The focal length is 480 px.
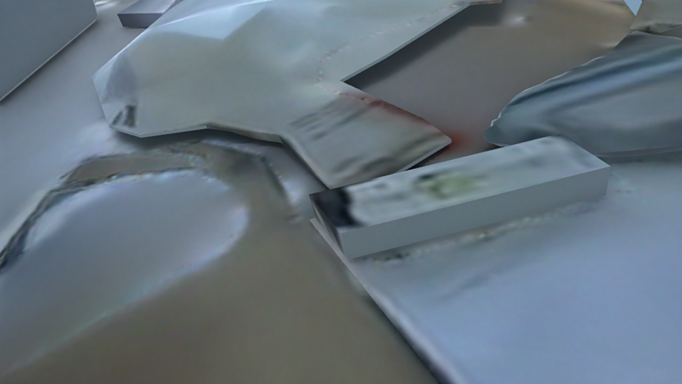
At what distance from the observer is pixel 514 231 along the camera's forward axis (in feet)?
0.438

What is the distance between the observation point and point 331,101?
0.652 feet

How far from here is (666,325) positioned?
0.335 feet

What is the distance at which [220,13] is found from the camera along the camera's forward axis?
0.271 metres

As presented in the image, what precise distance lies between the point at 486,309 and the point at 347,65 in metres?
0.135

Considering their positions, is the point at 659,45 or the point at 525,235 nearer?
the point at 525,235

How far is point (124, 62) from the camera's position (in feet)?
0.833

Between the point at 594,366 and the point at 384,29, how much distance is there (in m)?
0.174

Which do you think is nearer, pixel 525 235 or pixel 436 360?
pixel 436 360

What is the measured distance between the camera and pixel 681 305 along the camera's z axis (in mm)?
105

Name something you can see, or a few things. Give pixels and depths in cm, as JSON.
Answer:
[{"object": "small white box", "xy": [443, 198], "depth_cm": 13.3}]

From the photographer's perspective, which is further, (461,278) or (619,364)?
(461,278)

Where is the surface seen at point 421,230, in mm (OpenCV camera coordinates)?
(23, 11, 133)

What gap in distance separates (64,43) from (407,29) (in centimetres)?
26.5

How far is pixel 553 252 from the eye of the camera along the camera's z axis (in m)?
0.124

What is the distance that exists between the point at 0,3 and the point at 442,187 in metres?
0.300

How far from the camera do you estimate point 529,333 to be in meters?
0.107

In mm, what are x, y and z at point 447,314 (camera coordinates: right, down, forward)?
(26, 30, 116)
